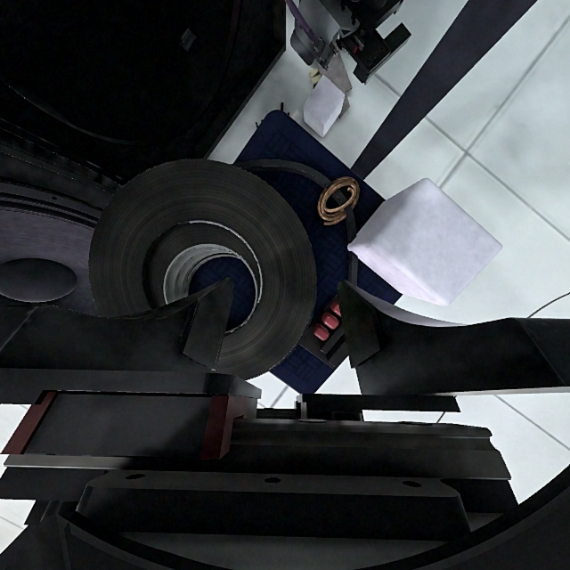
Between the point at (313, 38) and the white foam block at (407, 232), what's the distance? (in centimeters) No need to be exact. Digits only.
25
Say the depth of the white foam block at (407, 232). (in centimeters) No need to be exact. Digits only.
15
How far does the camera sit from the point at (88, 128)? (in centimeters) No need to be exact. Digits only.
48
